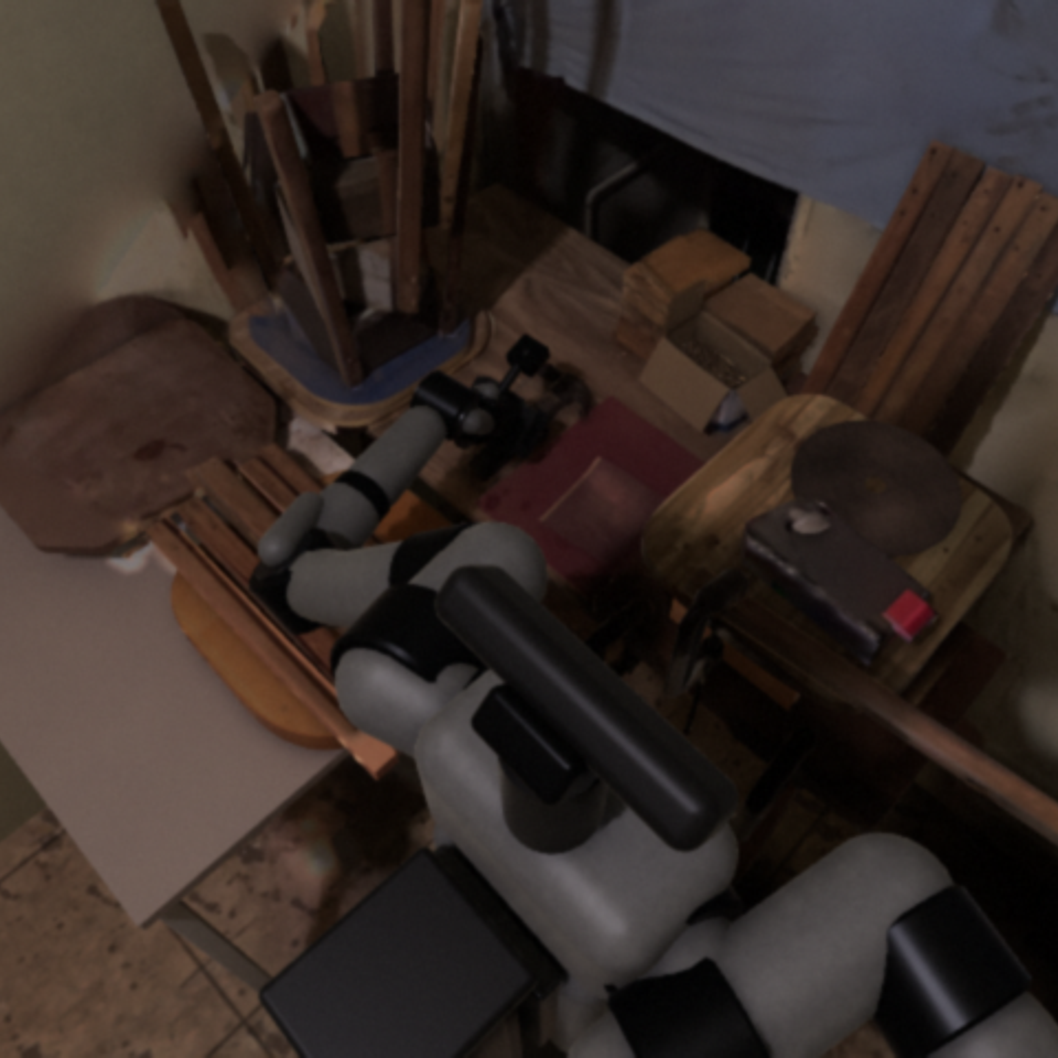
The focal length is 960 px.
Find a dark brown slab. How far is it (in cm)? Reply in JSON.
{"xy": [71, 444], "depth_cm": 125.0}
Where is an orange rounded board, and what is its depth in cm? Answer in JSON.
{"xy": [243, 666], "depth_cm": 111.6}
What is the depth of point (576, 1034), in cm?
73.7
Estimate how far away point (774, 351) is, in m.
1.311
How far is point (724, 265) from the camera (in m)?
1.358
